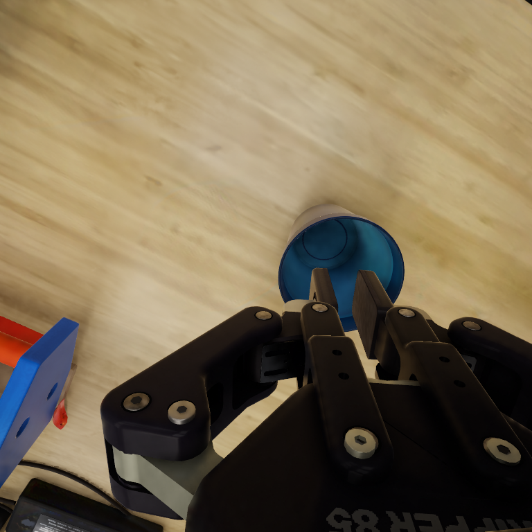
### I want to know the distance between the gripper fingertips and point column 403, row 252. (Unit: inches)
Around 6.6 inches.

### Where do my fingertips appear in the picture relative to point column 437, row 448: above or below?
Above.

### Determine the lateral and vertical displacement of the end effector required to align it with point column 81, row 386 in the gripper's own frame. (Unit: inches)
8.4 inches to the left, 6.8 inches down.

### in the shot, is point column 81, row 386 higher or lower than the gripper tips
Lower.

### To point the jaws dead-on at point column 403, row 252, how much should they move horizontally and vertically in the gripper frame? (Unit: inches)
3.0 inches to the right, 1.4 inches down.

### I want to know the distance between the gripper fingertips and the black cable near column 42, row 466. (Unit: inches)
Around 16.0 inches.

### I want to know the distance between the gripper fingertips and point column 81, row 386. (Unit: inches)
Around 12.1 inches.

